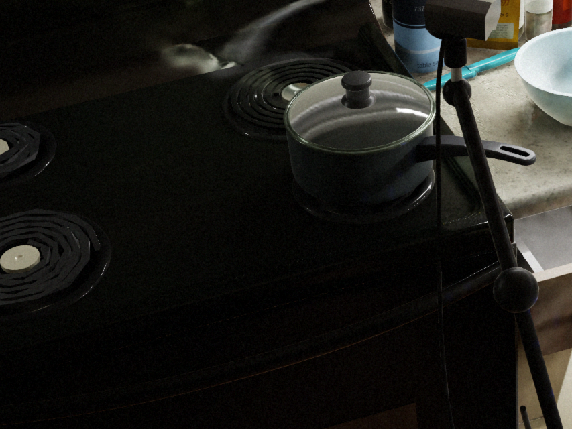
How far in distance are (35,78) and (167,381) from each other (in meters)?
0.63

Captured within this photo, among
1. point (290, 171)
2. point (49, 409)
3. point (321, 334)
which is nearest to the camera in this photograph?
point (49, 409)

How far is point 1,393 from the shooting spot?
1.54 m

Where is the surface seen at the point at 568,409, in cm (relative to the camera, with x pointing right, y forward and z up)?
(31.8, 149.4, -22.0)

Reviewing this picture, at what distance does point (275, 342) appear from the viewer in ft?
5.28

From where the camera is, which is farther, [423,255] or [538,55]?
[538,55]

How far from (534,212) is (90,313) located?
591 mm

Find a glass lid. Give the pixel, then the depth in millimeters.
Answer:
(363, 102), 1631 millimeters

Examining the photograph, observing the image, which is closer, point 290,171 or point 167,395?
point 167,395

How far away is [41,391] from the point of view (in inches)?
61.21

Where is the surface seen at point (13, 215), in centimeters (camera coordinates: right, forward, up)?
(-35.1, 171.1, -0.1)

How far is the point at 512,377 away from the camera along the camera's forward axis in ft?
5.76

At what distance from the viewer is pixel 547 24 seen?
1996mm

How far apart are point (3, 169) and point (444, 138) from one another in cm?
61.1

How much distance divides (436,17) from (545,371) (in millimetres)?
364

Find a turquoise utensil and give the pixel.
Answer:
(507, 57)

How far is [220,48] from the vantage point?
199.9cm

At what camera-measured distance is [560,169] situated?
1.76m

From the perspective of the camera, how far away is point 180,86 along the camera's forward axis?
1953 mm

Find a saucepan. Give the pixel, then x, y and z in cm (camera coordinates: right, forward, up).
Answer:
(354, 179), at (8.3, 160.8, 4.2)
